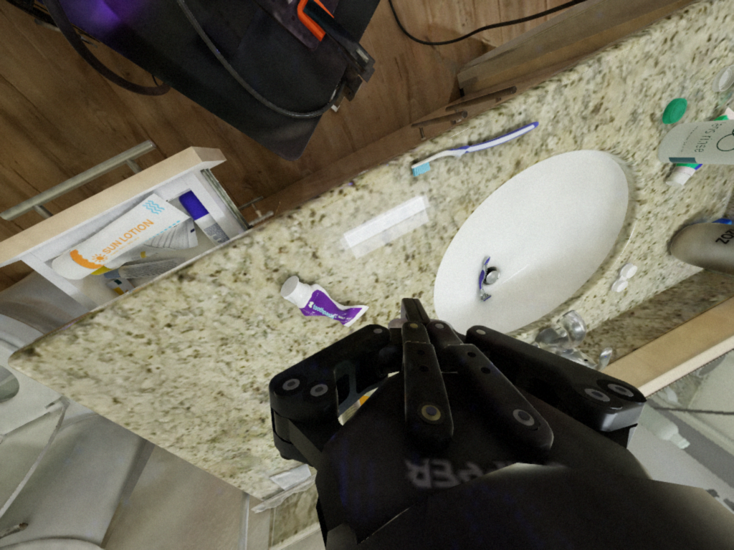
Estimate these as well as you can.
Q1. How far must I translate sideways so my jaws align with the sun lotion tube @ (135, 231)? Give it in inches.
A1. left by 13.1 inches

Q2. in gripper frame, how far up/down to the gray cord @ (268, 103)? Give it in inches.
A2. up by 7.7 inches

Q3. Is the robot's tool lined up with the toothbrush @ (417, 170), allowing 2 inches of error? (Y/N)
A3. N

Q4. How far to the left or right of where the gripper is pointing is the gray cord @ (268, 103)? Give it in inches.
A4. left by 6.2 inches

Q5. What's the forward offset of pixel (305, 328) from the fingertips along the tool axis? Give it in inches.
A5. 7.4 inches

